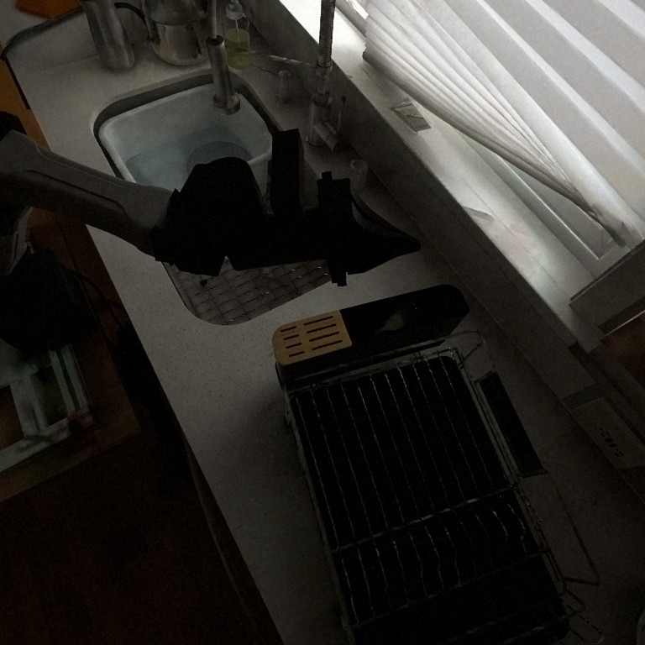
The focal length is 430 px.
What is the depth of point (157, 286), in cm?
84.4
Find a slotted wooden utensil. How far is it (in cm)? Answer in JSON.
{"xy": [310, 334], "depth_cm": 61.6}
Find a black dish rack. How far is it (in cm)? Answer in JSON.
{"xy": [425, 506], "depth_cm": 66.4}
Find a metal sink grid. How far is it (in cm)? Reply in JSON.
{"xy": [202, 283], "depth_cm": 109.9}
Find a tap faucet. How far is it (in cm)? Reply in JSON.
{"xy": [317, 127], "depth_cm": 97.4}
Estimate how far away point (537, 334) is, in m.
0.788
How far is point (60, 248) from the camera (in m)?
1.066
